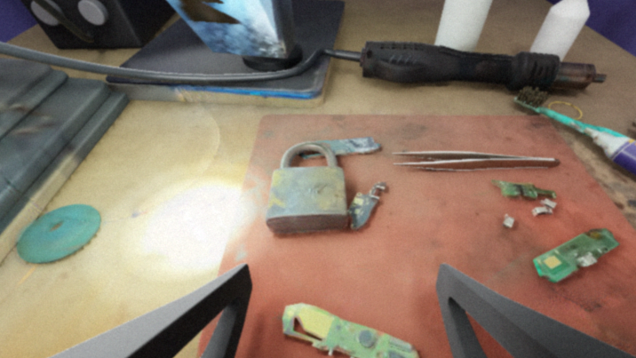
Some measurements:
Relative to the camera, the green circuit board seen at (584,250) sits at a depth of 15 centimeters.
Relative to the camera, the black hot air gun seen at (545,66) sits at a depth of 25 centimeters.
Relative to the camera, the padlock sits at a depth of 16 centimeters.
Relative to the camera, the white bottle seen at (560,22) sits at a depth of 26 centimeters.
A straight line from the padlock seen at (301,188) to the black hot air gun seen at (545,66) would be 25 centimeters long.
